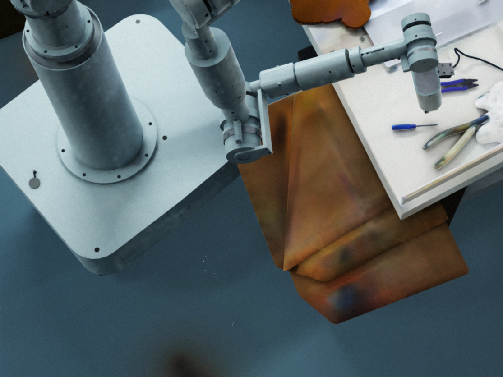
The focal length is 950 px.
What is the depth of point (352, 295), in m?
1.979
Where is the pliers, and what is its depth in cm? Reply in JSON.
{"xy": [477, 121], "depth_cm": 197.4}
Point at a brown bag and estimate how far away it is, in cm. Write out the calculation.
Location: (436, 262)
Edges: (305, 300), (459, 250)
Size in pixels = √((459 - 305)² + (300 - 250)²) = 162 px
Actual size ≈ 34.5 cm
Distance = focal length × actual size / size in pixels = 950 × 34.5 / 162 = 202.3 cm
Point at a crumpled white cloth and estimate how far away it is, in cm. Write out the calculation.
Location: (495, 97)
Edges: (498, 81), (499, 142)
Size in pixels = √((499 - 498)² + (142 - 81)²) = 61 px
Actual size ≈ 13.4 cm
Distance = focal length × actual size / size in pixels = 950 × 13.4 / 61 = 208.7 cm
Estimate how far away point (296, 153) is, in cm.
205.0
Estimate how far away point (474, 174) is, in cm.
195.0
